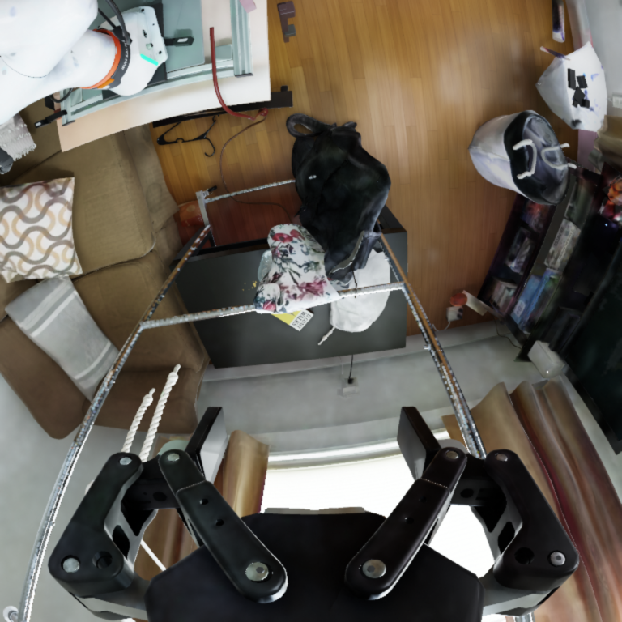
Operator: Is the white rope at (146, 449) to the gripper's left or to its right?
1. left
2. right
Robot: 1.
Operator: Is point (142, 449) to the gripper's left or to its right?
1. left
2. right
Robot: 1.
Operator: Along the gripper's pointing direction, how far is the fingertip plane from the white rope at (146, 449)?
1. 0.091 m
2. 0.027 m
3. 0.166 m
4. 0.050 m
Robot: 3.
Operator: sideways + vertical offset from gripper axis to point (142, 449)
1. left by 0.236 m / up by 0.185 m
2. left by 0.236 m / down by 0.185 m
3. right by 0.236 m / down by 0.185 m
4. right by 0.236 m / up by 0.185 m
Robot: 2.
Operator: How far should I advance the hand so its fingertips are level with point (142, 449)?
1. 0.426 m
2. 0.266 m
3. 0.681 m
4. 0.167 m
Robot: 4.
